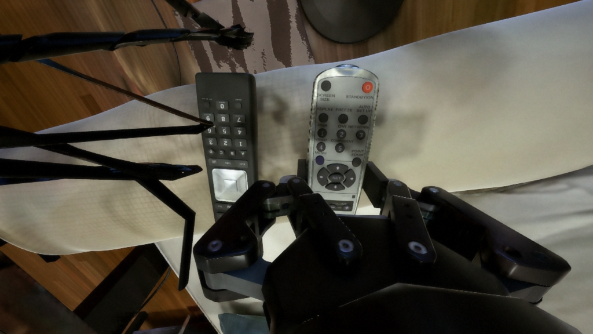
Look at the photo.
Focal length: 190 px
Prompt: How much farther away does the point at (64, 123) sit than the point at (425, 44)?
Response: The point at (64, 123) sits 67.9 centimetres further back.

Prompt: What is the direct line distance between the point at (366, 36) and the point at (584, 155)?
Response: My estimate is 66.1 centimetres.

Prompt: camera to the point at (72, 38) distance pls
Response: The point at (72, 38) sits about 3.3 centimetres away.

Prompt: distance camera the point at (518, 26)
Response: Roughly 17.3 centimetres from the viewpoint.

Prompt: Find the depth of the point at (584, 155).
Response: 19.1 centimetres.

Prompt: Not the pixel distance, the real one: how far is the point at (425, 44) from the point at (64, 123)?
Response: ~136.1 centimetres

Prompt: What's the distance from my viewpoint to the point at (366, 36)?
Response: 67.6 centimetres from the camera.

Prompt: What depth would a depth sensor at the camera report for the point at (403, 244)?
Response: Roughly 7.0 centimetres from the viewpoint.

